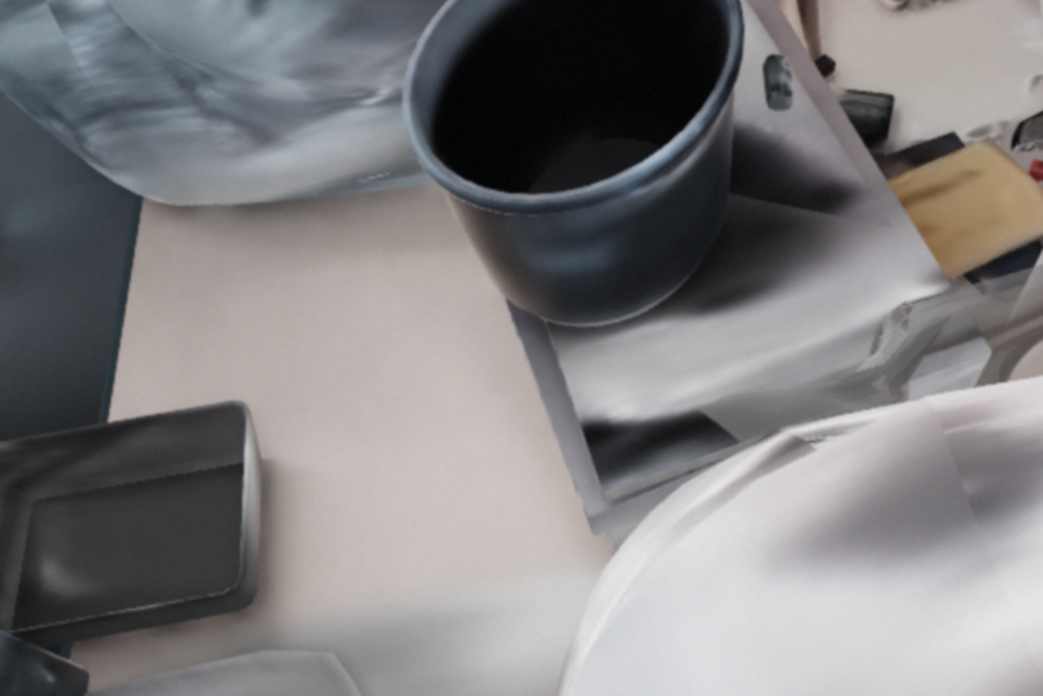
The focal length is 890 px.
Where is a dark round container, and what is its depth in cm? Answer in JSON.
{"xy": [625, 117], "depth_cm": 47.5}
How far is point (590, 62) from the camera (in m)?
0.457
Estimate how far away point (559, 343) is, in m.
0.438
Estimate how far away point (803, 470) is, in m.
0.192
